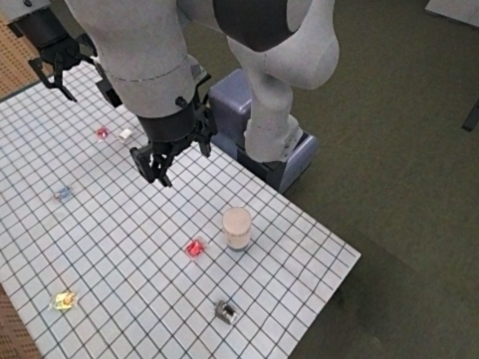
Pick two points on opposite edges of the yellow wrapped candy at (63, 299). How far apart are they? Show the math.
Physical span ~ 7.2 cm
Opposite edges: (49, 302), (78, 298)
Apparent span = sqrt((78 - 49)**2 + (302 - 298)**2) = 29 px
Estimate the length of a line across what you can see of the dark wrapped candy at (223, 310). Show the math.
Physical span ~ 6.9 cm
Opposite edges: (213, 303), (236, 320)
Apparent span = sqrt((236 - 213)**2 + (320 - 303)**2) = 29 px
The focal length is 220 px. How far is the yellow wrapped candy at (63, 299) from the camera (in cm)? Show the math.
Distance = focal length * physical span / apparent span = 220 * 7.2 / 29 = 54.6 cm
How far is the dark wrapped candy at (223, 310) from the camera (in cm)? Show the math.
Distance = focal length * physical span / apparent span = 220 * 6.9 / 29 = 52.3 cm
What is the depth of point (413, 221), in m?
1.406
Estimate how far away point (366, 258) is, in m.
1.306
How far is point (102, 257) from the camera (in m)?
0.613
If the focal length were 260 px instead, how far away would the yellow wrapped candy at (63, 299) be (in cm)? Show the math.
Distance = focal length * physical span / apparent span = 260 * 7.2 / 29 = 64.6 cm
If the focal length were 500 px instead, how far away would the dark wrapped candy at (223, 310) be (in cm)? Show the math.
Distance = focal length * physical span / apparent span = 500 * 6.9 / 29 = 119.0 cm
